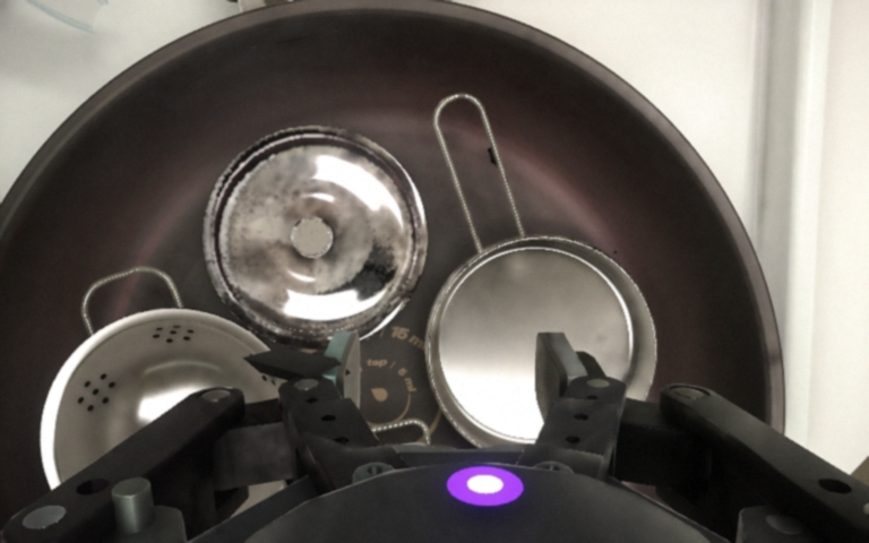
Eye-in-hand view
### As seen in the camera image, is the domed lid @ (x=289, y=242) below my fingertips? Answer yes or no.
No

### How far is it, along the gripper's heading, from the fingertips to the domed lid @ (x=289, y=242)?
10.3 cm

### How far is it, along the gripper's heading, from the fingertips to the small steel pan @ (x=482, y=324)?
11.0 cm

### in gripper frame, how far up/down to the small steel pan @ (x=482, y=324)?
Down 2.3 cm

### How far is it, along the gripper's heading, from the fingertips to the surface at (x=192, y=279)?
10.8 cm

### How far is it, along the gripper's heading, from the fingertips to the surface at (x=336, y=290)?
9.9 cm

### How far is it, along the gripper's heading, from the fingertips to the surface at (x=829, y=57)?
15.2 cm

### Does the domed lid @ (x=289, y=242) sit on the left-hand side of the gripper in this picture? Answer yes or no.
Yes

